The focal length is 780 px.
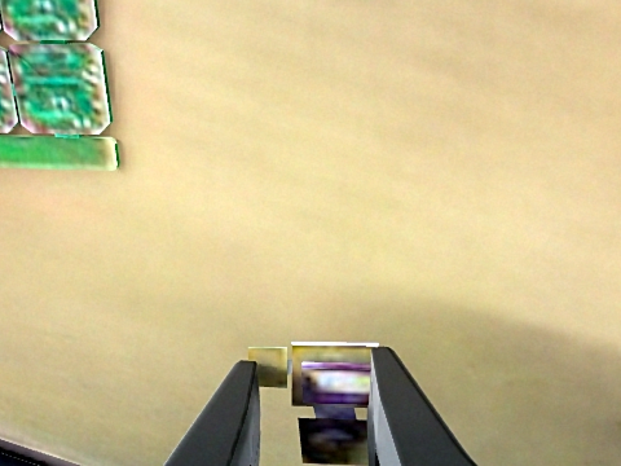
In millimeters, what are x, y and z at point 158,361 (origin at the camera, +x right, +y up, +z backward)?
(-33, -28, -169)

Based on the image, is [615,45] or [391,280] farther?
[391,280]

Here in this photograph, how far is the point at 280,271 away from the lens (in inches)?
6.11

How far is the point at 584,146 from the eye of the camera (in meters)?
0.135

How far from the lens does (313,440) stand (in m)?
0.122

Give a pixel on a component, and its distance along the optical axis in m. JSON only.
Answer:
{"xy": [325, 386], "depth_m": 0.113}

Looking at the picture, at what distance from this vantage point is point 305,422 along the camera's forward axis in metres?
0.120

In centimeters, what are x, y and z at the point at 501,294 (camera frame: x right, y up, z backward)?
(3.6, -1.2, -14.8)

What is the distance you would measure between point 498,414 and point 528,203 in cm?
4.6

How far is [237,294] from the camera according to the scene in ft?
0.522

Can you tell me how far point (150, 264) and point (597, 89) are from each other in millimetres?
91

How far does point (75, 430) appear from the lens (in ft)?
0.595

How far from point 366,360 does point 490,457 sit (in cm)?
6.6

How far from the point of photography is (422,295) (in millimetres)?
151

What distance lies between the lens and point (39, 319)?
0.560ft

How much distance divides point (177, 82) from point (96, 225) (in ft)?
0.118

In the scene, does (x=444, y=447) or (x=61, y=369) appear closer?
(x=444, y=447)
